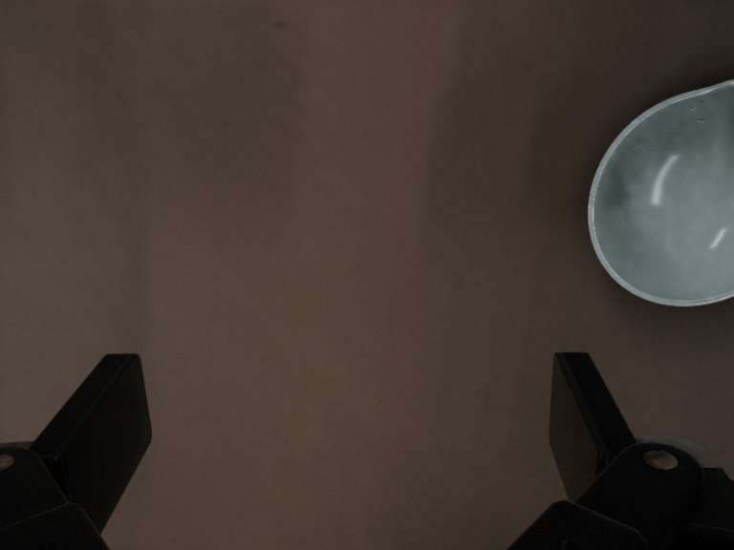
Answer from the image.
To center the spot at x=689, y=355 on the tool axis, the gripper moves 0.12 m to the right and 0.04 m down.
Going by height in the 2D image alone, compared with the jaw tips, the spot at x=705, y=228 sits higher.
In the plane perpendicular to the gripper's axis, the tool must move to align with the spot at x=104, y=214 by 0.09 m to the left and 0.01 m up.
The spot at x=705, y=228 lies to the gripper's right.
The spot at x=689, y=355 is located 0.16 m from the end effector's fingertips.
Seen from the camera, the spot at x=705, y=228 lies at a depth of 0.24 m.
